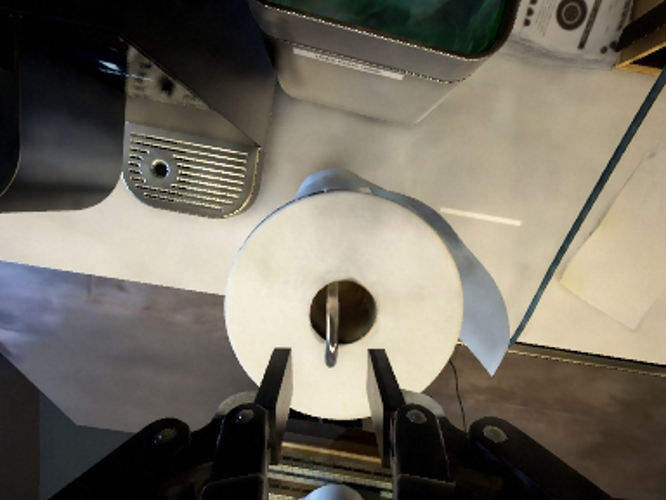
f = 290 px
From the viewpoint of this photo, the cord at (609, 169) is 35.3 cm away.
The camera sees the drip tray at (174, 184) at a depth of 42.8 cm.
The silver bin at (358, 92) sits 37.3 cm from the camera.
